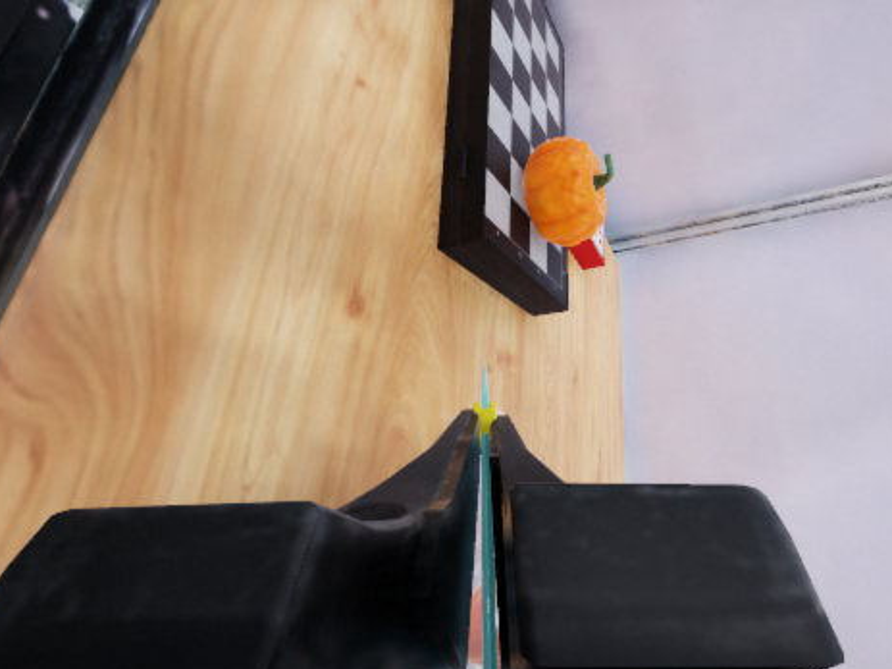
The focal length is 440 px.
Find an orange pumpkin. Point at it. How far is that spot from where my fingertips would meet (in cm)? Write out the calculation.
Where the fingertips would meet: pixel (484, 407), depth ≈ 14.2 cm
Orange pumpkin: pixel (559, 170), depth ≈ 31.7 cm
Forward = object depth - fingertip depth = 31.7 - 14.2 = 17.5 cm
Right of the fingertips ≈ 4.8 cm
Down from the fingertips ≈ -14.7 cm
Total distance = sqrt(forward^2 + right^2 + down^2) = sqrt(17.5^2 + 4.8^2 + (-14.7)^2) = 23.4 cm
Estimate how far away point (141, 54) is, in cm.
15.5
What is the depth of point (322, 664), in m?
0.034
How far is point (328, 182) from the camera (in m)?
0.224
